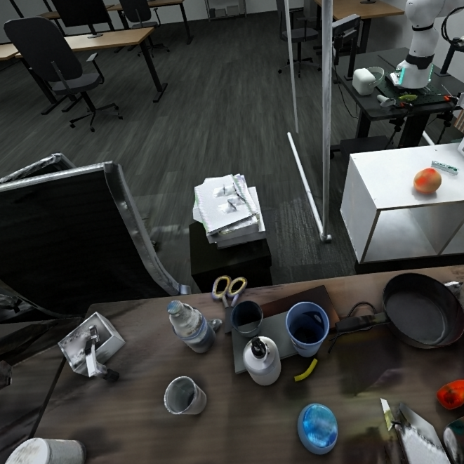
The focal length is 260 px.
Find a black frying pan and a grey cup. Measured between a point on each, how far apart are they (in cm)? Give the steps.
Black frying pan: at (408, 314), depth ~ 62.7 cm
Grey cup: at (184, 397), depth ~ 53.3 cm
Difference across the image ~ 53.8 cm
Depth difference = 62.7 - 53.3 = 9.4 cm
Total distance = sqrt(difference across the image**2 + depth difference**2) = sqrt(53.8**2 + 9.4**2) = 54.6 cm
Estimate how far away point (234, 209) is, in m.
1.04
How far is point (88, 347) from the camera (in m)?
0.56
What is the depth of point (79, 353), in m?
0.59
